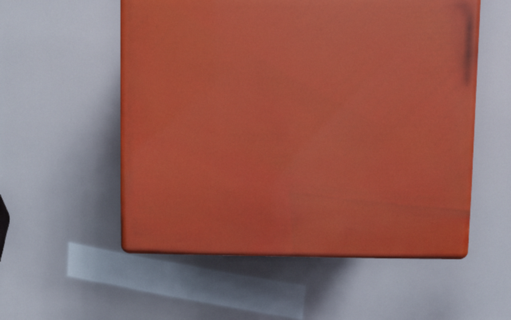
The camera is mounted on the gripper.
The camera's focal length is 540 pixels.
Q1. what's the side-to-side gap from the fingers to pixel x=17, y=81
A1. The lateral move that lines the hand up with pixel x=17, y=81 is 2.5 inches left.

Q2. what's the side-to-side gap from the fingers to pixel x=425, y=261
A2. The lateral move that lines the hand up with pixel x=425, y=261 is 1.3 inches right.

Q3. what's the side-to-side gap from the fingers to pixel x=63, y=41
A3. The lateral move that lines the hand up with pixel x=63, y=41 is 2.0 inches left.

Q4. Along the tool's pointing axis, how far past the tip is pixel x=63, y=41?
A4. Pixel x=63, y=41 lies ahead of the gripper tips, along the gripper axis, by 1.9 inches.

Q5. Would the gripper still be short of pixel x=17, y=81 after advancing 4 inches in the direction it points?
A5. no

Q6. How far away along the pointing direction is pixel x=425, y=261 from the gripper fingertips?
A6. Ignoring sideways offset, pixel x=425, y=261 is ahead of the fingertips along the gripper's pointing direction by 0.6 inches.

